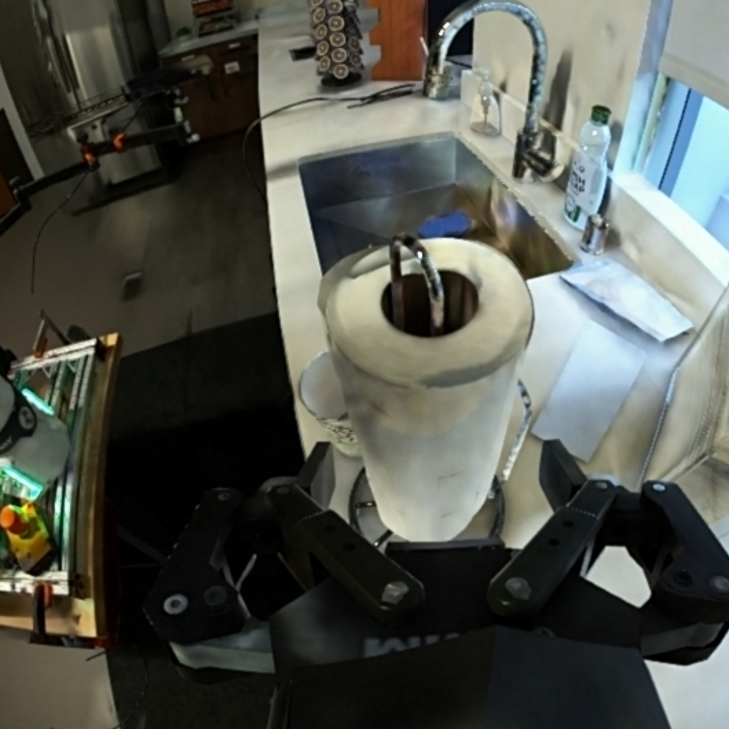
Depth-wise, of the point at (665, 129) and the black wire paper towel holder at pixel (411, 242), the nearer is the black wire paper towel holder at pixel (411, 242).
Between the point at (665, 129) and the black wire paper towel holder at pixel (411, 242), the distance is 27.8in.
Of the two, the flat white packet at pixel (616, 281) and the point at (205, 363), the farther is the point at (205, 363).
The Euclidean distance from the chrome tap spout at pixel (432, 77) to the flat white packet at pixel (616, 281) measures 17.2in.
